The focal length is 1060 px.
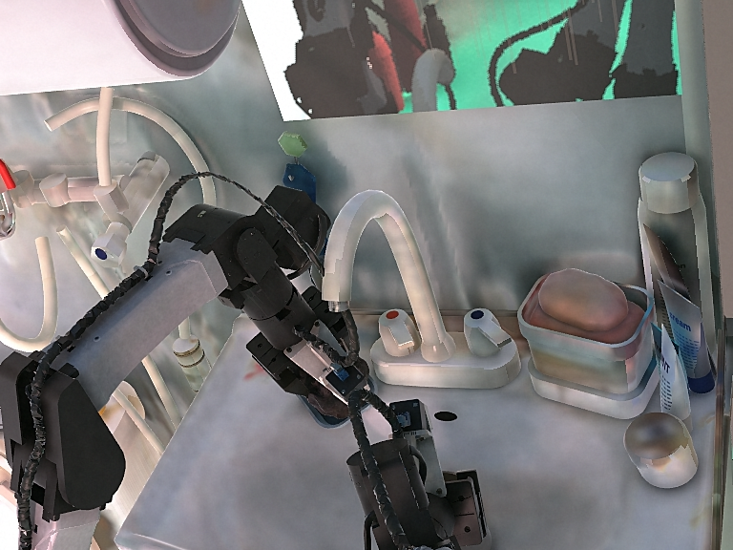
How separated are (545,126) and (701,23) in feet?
0.62

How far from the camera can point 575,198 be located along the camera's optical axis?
42.54 inches

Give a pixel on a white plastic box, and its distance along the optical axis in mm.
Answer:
[595,376], 1071 mm

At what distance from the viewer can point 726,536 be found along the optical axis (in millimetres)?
1335

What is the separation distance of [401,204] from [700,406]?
1.227ft

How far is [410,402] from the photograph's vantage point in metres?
1.00

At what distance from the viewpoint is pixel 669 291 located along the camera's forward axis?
3.394 ft

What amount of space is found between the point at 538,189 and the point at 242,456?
1.443 ft

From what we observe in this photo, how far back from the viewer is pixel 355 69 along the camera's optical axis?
105.4cm

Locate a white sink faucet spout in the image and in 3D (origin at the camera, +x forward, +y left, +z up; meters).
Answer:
[386, 206], at (1.027, -0.019, 0.066)

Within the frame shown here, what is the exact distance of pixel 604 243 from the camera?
1107mm

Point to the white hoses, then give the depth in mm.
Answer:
(43, 253), 1235 mm

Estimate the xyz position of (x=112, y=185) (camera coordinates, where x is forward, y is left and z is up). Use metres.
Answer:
(1.136, 0.273, 0.096)

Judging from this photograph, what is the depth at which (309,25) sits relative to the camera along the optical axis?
1.04m

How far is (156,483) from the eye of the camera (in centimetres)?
115.3

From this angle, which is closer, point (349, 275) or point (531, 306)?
point (349, 275)

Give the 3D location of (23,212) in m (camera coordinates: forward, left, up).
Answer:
(1.348, 0.436, 0.080)

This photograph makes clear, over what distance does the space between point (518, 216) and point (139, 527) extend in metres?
0.52

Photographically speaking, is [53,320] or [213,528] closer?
[213,528]

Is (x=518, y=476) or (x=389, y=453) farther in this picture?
(x=518, y=476)
